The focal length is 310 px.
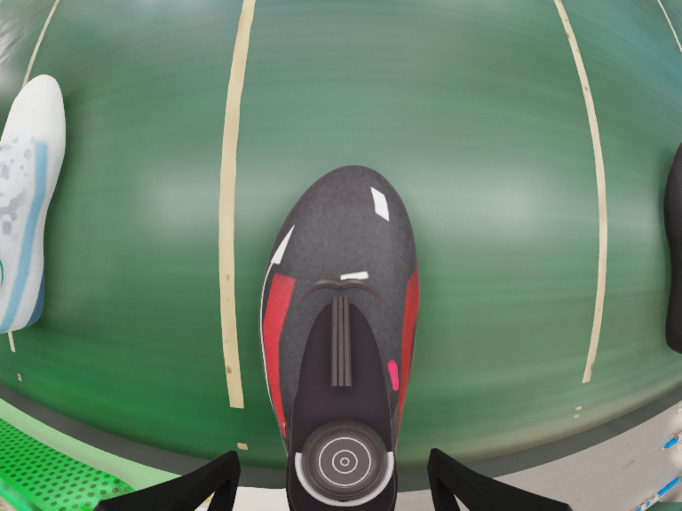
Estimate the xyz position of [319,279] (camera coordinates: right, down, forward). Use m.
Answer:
(-0.011, 0.012, 0.153)

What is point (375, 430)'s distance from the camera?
0.111 meters

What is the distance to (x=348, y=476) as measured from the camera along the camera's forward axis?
0.085m

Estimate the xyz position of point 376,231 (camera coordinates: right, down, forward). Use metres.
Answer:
(0.018, -0.012, 0.157)

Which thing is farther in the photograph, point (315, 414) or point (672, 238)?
point (672, 238)

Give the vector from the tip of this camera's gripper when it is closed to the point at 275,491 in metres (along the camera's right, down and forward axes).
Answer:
(-0.045, 0.083, 0.064)

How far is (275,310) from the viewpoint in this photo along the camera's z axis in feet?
0.505

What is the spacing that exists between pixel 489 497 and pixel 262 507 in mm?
204

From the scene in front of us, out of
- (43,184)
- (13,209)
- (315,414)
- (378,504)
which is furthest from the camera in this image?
(43,184)

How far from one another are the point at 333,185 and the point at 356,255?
3.9 cm

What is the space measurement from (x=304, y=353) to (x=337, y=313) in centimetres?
2.4

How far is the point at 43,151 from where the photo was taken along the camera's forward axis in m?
0.165

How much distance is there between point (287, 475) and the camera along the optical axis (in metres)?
0.127

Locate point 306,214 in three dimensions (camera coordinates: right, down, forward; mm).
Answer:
(-18, -21, 159)

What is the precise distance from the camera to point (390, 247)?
6.23 inches

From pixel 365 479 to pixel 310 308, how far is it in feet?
0.275

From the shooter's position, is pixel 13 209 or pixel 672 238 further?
pixel 672 238

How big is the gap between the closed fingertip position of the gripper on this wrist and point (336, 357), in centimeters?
5.3

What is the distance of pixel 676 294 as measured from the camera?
0.613ft

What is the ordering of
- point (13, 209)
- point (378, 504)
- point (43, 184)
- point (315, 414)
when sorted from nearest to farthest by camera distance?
point (378, 504) → point (315, 414) → point (13, 209) → point (43, 184)

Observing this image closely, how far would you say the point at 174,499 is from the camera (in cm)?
6.5

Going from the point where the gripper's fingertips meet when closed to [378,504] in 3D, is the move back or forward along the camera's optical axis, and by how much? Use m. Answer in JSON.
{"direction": "back", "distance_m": 0.030}

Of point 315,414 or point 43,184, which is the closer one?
point 315,414

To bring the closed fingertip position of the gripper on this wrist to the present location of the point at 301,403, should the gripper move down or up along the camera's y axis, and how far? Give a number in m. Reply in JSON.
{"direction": "up", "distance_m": 0.032}

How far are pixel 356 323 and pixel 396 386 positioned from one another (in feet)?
0.115

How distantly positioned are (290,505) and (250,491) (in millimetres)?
88

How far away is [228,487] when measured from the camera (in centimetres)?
10.3
